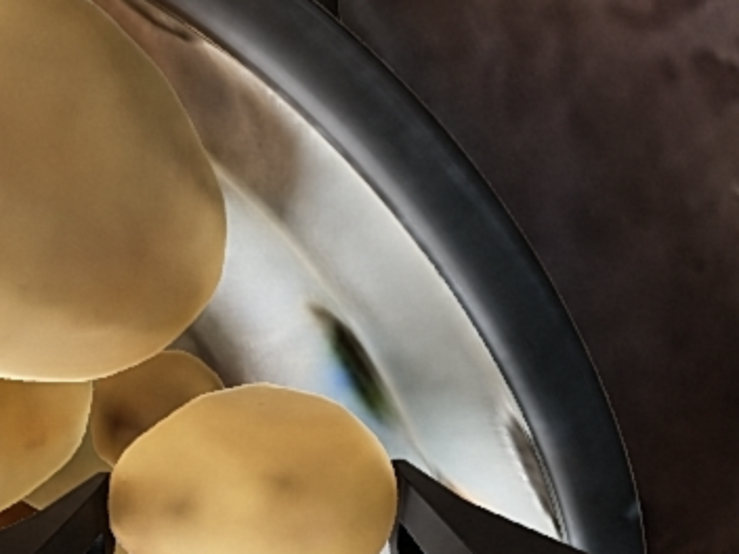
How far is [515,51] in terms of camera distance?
18.7 cm

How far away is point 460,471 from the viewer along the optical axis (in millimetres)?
188

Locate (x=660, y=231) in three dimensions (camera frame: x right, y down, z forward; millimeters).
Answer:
(72, -12, 194)

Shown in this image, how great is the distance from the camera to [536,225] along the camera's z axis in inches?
7.78

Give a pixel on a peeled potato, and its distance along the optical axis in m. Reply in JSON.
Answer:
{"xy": [315, 487], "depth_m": 0.137}

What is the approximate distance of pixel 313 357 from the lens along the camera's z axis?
0.212 metres

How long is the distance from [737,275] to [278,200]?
0.378 feet

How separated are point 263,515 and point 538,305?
0.204 feet

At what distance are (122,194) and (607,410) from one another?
3.91 inches

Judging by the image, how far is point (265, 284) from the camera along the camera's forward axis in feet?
0.675

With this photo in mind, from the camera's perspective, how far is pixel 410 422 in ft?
0.644

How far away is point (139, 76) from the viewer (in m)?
0.136

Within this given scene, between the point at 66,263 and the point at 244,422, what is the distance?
0.142 ft

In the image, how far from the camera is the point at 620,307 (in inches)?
7.90

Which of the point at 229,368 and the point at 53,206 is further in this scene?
the point at 229,368

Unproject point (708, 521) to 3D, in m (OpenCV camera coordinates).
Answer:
(0.099, 0.067, 0.214)
